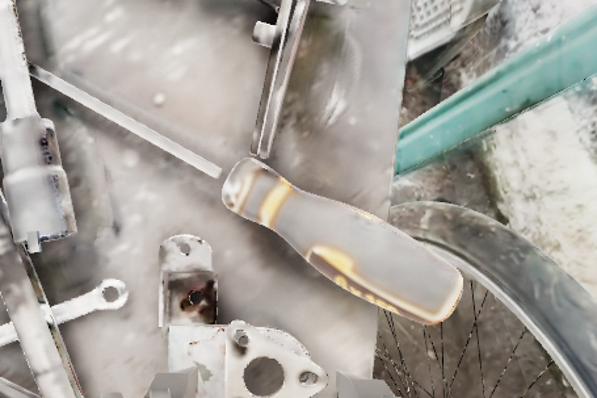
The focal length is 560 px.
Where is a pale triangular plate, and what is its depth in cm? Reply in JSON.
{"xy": [294, 386], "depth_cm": 23.5}
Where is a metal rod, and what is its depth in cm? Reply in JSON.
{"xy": [270, 108], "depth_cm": 23.8}
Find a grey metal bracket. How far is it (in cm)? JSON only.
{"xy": [201, 343], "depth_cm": 24.1}
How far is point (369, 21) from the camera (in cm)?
26.8
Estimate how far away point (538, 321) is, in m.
0.494
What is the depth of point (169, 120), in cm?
27.1
